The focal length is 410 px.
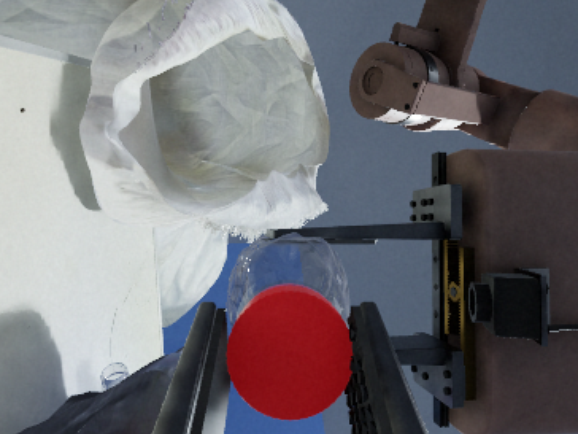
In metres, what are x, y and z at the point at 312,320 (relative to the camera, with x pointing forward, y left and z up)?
(0.095, -0.005, -0.024)

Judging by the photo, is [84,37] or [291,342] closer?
[291,342]

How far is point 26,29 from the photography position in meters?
0.59

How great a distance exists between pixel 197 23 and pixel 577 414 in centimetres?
45.9

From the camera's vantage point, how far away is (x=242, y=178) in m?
0.72

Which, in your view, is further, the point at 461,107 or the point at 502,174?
the point at 461,107

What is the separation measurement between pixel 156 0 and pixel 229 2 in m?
0.09

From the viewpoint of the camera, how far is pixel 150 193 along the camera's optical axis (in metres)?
0.41

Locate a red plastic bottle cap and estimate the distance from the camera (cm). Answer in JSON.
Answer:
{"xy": [292, 374], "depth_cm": 9.5}

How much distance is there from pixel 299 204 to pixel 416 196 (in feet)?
1.09

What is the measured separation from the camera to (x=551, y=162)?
0.21m

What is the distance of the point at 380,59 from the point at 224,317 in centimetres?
31.7

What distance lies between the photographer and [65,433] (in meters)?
0.27

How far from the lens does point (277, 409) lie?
9.5cm

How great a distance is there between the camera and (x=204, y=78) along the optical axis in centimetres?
94.2

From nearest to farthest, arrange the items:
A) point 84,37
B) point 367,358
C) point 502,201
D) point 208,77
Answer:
1. point 367,358
2. point 502,201
3. point 84,37
4. point 208,77

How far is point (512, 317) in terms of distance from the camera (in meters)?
0.16

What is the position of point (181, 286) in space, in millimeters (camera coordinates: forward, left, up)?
(920, 245, -159)
